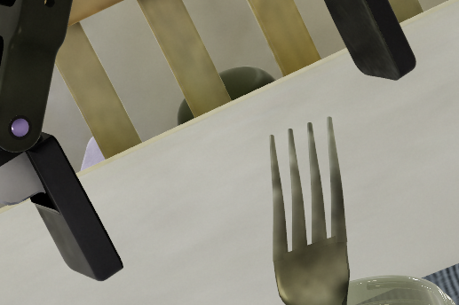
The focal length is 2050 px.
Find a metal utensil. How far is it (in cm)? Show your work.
Location: (311, 278)
Edges: (272, 256), (346, 246)
Size in the image = sqrt((346 - 272)**2 + (256 - 246)**2) = 75 px
Actual size ~ 2.1 cm
Depth = focal length * actual size / size in the image = 2050 * 2.1 / 75 = 57.4 cm
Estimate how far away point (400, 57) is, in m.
0.514
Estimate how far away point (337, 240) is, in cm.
56.1
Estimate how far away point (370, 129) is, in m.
1.029
